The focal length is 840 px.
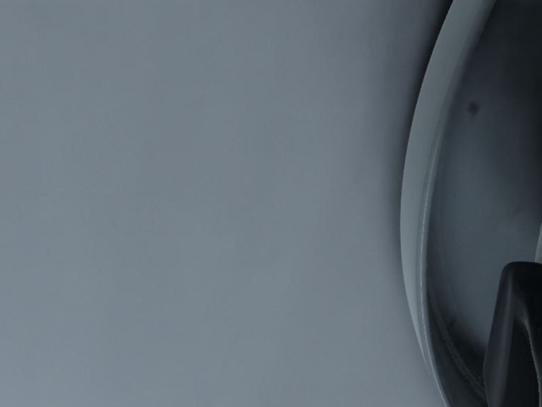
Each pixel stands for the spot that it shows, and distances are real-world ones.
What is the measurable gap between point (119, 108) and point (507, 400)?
0.239 feet

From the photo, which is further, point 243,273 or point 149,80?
point 243,273

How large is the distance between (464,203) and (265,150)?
0.149 ft

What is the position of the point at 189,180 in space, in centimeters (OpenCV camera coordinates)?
(-1.4, -0.4, 14.5)

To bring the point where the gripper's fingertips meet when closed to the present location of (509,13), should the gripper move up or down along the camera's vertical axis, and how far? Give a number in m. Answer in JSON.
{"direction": "up", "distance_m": 0.051}

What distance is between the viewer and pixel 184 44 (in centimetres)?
13.5

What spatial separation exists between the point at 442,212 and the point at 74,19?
8.2 cm

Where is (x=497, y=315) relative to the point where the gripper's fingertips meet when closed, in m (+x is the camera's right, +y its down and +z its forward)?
(-0.009, 0.000, -0.003)

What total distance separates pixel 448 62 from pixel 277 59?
0.028 m

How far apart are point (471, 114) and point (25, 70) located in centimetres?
8.3

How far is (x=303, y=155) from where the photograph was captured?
6.01 inches

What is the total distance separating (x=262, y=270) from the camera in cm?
16.0

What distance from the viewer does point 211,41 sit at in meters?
0.136

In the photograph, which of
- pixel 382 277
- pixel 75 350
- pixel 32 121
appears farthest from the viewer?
pixel 382 277

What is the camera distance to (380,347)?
181mm

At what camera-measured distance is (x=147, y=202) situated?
0.144 metres

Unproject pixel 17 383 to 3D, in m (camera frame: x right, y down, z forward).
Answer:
(-0.045, 0.032, 0.148)

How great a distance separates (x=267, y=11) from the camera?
5.44 inches

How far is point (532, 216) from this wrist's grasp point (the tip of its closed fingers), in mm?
60

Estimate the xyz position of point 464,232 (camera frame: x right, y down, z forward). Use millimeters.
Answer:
(39, 6, 172)

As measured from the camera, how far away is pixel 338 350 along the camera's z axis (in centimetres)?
17.6

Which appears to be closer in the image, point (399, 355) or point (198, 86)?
point (198, 86)

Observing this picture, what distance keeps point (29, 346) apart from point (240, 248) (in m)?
0.042

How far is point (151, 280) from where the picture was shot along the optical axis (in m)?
0.151

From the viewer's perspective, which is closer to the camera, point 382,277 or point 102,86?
point 102,86

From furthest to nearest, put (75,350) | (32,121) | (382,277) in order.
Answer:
1. (382,277)
2. (75,350)
3. (32,121)
